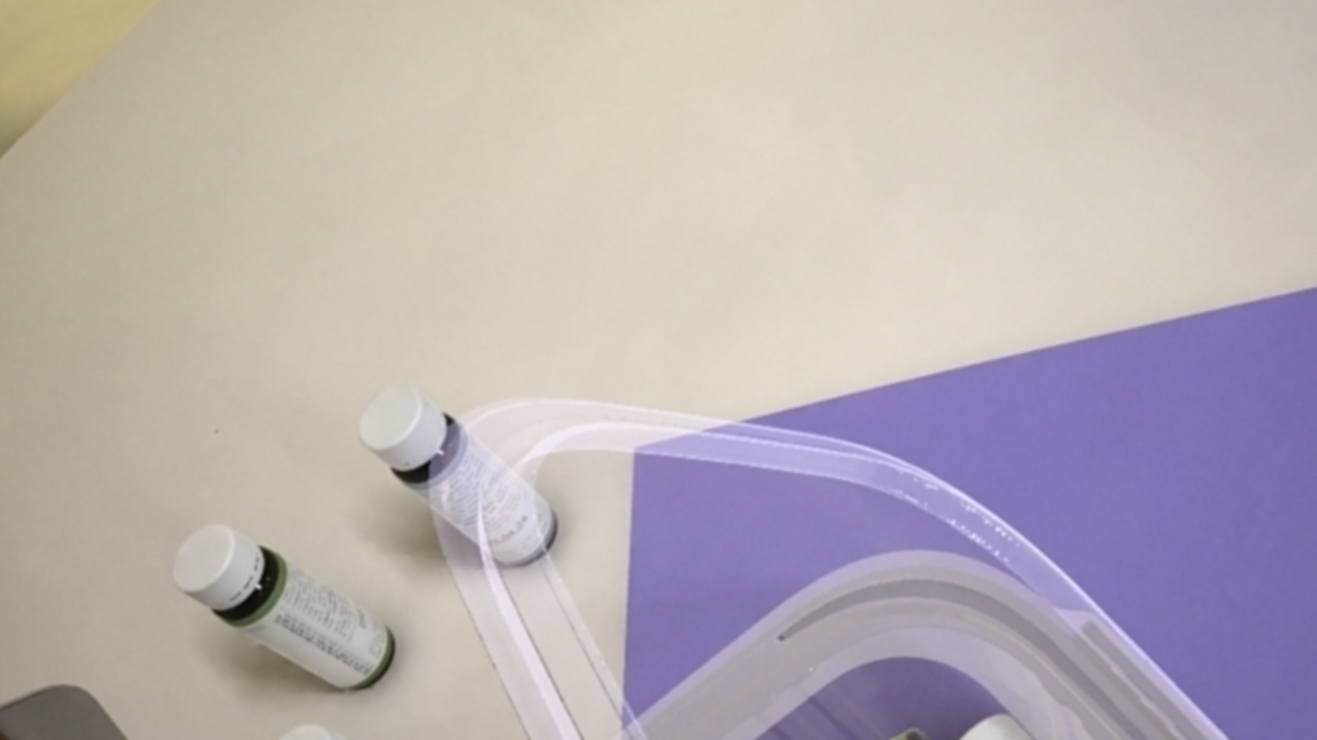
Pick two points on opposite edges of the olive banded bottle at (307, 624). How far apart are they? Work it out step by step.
Physical size ≈ 2.3 cm
Opposite edges: (287, 657), (331, 589)
Size in pixels = sqrt((331 - 287)^2 + (657 - 589)^2) = 81 px
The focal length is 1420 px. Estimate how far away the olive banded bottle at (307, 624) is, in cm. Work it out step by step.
Depth = focal length * physical size / size in pixels = 1420 * 2.3 / 81 = 40.3 cm
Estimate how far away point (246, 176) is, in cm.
62.4
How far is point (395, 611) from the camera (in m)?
0.463
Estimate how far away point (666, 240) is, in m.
0.507
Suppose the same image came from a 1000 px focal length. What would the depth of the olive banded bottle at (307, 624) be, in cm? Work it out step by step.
Depth = focal length * physical size / size in pixels = 1000 * 2.3 / 81 = 28.4 cm
